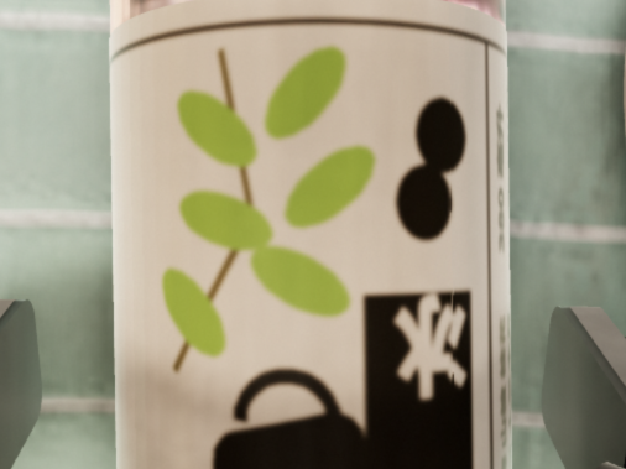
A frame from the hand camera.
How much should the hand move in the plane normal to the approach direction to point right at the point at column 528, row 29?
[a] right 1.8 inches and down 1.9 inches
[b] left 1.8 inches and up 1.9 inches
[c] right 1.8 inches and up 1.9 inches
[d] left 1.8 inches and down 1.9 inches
c

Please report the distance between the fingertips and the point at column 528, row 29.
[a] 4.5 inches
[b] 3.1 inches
b

